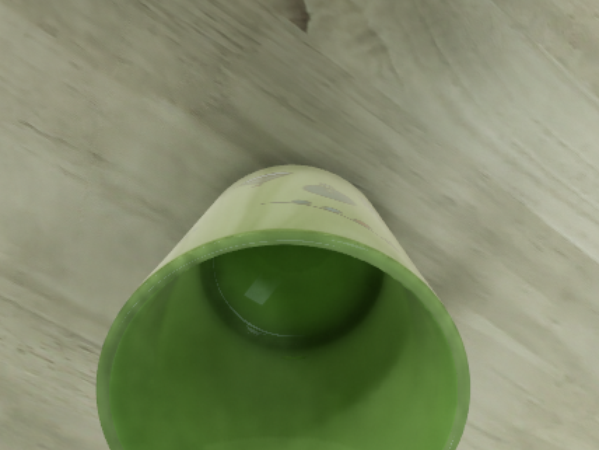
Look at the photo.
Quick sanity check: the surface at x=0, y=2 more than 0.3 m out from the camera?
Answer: No.
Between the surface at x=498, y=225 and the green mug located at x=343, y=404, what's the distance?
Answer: 0.102 m.
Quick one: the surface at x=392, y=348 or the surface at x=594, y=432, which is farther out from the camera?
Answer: The surface at x=594, y=432.
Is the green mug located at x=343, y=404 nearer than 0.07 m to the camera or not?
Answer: No.
